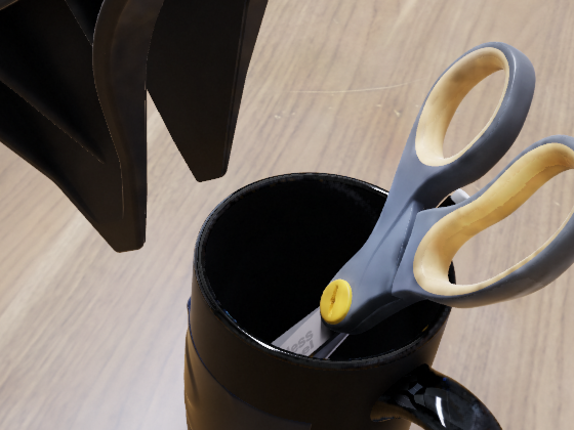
Estimate the distance that separates the spot at pixel <205, 250> and the scissors at <425, 230>. Give it in cm.
Answer:
7.6
Which is farther out, the spot at pixel <349, 228> or the scissors at <425, 230>?
Answer:
spot at pixel <349, 228>
Find the depth of the spot at pixel <159, 244>. Give it in cm.
Answer:
47.3
Estimate depth: the spot at pixel <56, 421>. Give it in cm.
Answer:
39.5
Given the spot at pixel <205, 250> and the spot at pixel <539, 308>, return the one farther from the camera.
Answer:
spot at pixel <539, 308>
